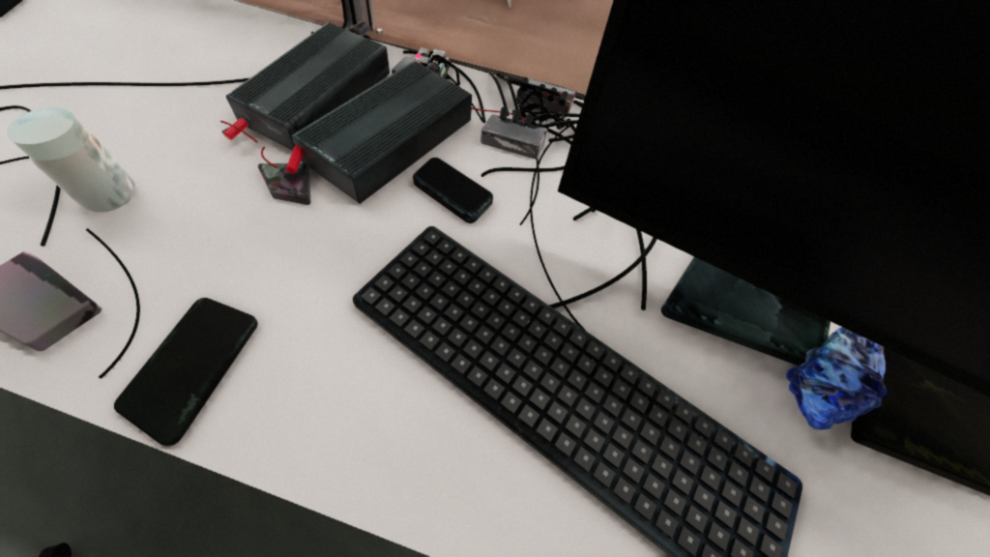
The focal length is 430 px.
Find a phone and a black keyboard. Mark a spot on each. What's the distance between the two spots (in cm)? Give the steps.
Phone: at (163, 391), depth ~ 41.9 cm
Black keyboard: at (653, 449), depth ~ 42.5 cm
Gap across the image ~ 48.2 cm
Depth gap = 42.5 - 41.9 = 0.6 cm
Straight-line distance = sqrt(gap across the image**2 + depth gap**2) = sqrt(48.2**2 + 0.6**2) = 48.2 cm
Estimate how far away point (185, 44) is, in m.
0.730
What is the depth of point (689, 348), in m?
0.504
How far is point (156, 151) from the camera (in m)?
0.597
